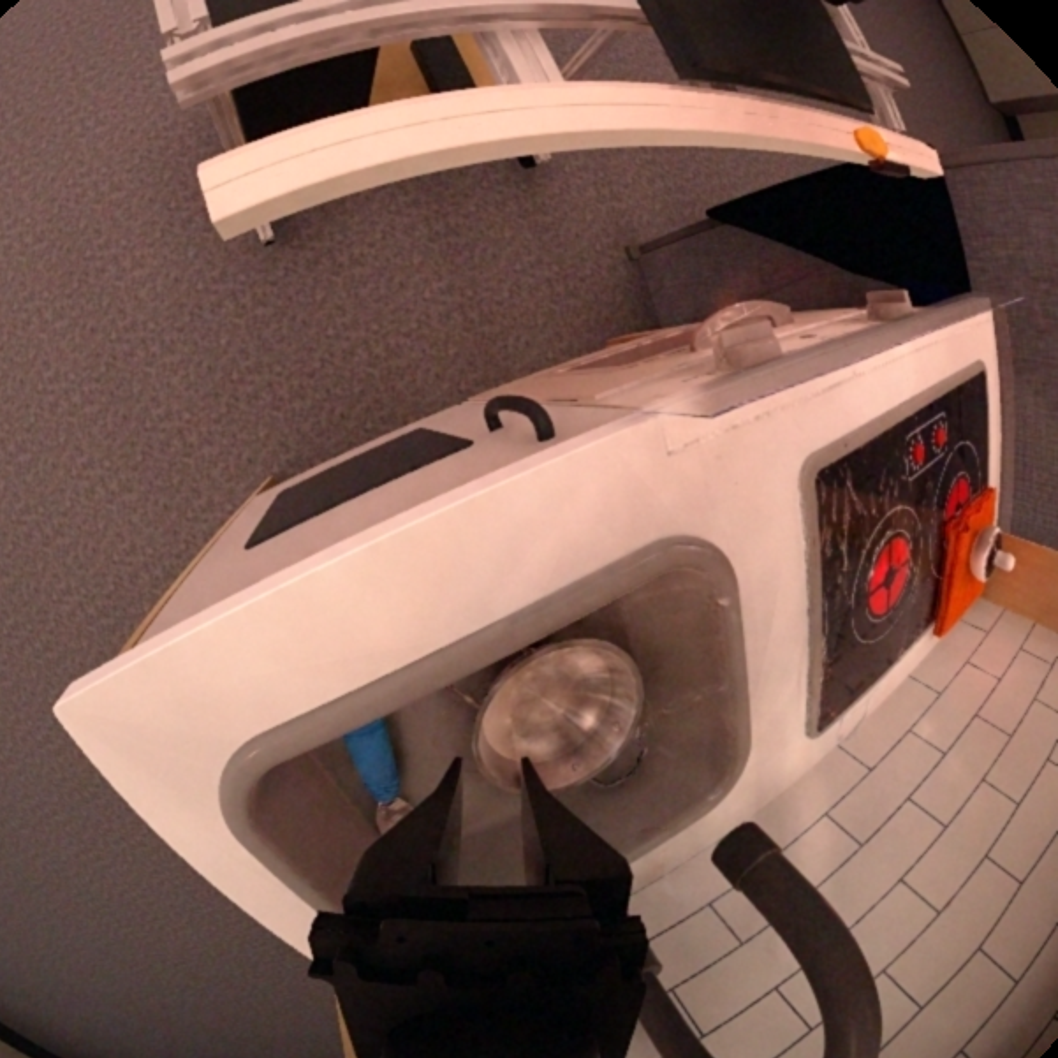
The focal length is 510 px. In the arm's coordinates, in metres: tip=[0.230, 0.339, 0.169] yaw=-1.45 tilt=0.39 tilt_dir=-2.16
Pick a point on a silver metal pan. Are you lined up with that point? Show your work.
Silver metal pan: at (597, 683)
Where the gripper would land: (449, 677)
Offset right in the image ≈ 0.084 m
Offset up in the image ≈ -0.015 m
Image right, in the arm's axes = (cos(yaw), sin(yaw)) = (cos(-1.45), sin(-1.45)) = (0.121, -0.993)
Image up, in the arm's axes = (-sin(yaw), cos(yaw)) = (0.993, 0.121)
Move = offset right × image right + offset up × image up = 0.084 × (0.121, -0.993) + (-0.015) × (0.993, 0.121) = (-0.005, -0.085) m
Goal = tip + move = (0.230, 0.339) + (-0.005, -0.085) = (0.225, 0.254) m
Distance to move = √((-0.005)² + (-0.085)²) = 0.085 m
Lined up (within 0.02 m)? 0.085 ≥ 0.02, so no
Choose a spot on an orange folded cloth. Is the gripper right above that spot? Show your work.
Orange folded cloth: at (958, 546)
Where the gripper would land: (449, 677)
Offset right in the image ≈ 0.364 m
Offset up in the image ≈ 0.065 m
Image right, in the arm's axes = (cos(yaw), sin(yaw)) = (cos(-1.45), sin(-1.45)) = (0.121, -0.993)
Image up, in the arm's axes = (-sin(yaw), cos(yaw)) = (0.993, 0.121)
Move = offset right × image right + offset up × image up = 0.364 × (0.121, -0.993) + 0.065 × (0.993, 0.121) = (0.109, -0.354) m
Goal = tip + move = (0.230, 0.339) + (0.109, -0.354) = (0.339, -0.015) m
Distance to move = √(0.109² + (-0.354)²) = 0.370 m
Lined up (within 0.02 m)? 0.370 ≥ 0.02, so no
